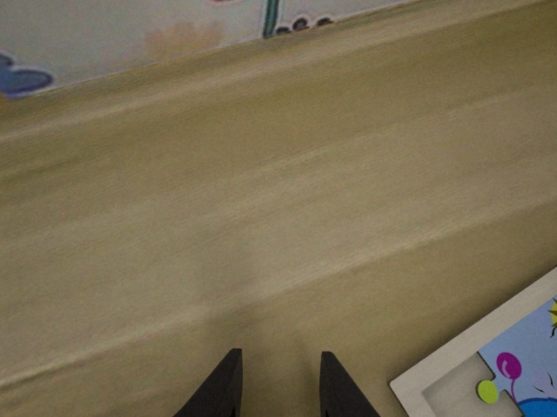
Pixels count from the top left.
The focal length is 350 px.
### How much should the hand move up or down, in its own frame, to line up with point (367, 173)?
Up by 1.2 inches.

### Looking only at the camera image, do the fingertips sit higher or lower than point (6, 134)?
Lower.

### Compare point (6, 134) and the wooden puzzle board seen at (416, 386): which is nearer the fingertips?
The wooden puzzle board.

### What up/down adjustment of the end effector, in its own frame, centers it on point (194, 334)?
Down by 1.2 inches.

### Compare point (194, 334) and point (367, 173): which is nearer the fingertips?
Point (194, 334).

